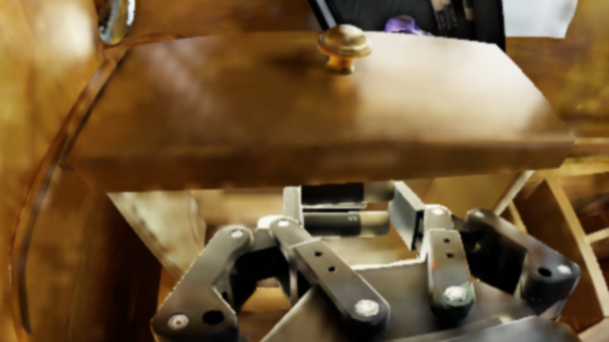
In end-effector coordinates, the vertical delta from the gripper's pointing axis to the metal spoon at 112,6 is 147 millimeters up.
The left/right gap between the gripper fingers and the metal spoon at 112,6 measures 206 millimeters left.
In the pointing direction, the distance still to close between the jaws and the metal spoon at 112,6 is 141 millimeters.
